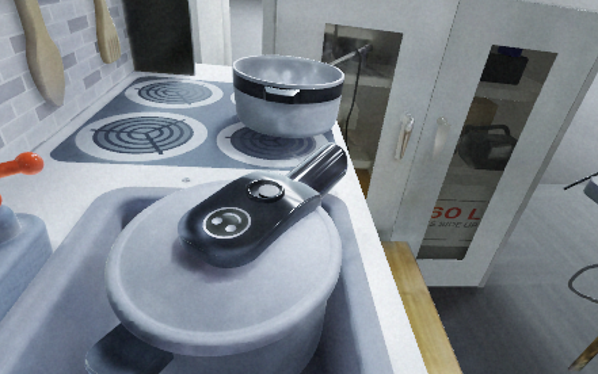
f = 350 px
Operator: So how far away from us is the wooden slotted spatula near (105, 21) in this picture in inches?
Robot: ~17.0 inches
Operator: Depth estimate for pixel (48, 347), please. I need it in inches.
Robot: ~7.3 inches
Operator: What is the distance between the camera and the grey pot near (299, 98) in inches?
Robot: ~13.7 inches
